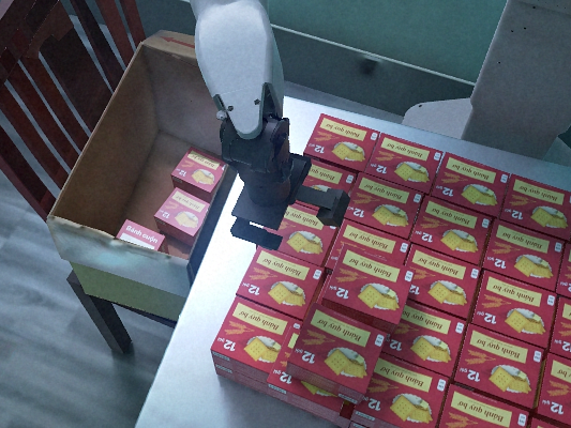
Query: Along the viewing direction, how far away is the biscuit box at (x=339, y=348) in centimeters? Reply in plain English.
Result: Depth: 92.2 centimeters.
Query: Please estimate how far point (x=321, y=209) lies from the chair at (x=16, y=39). (Unit: centimeters) Reply in plain English.
Result: I'd say 67.8 centimeters.
Query: Depth-wise, which is further back, point (x=467, y=5) or point (x=225, y=415)? Reply in plain English.
Result: It would be point (x=467, y=5).
Query: How far is point (x=321, y=209) from where the picture was taken in centimeters? Reply in plain English.
Result: Around 86.1 centimeters.
Query: Camera-to-point (x=117, y=198) range in centimeters? Reply in plain English.
Result: Looks like 156.0 centimeters.
